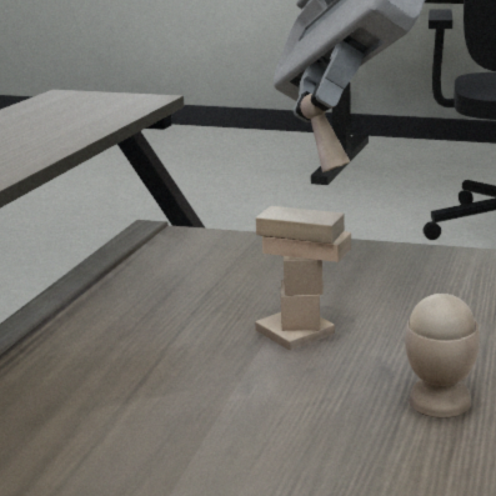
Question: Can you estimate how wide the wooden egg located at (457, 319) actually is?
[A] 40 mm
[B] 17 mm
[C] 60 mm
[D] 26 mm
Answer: A

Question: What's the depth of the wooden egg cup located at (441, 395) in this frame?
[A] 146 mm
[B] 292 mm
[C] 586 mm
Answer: C

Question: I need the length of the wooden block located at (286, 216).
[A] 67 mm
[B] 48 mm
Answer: A

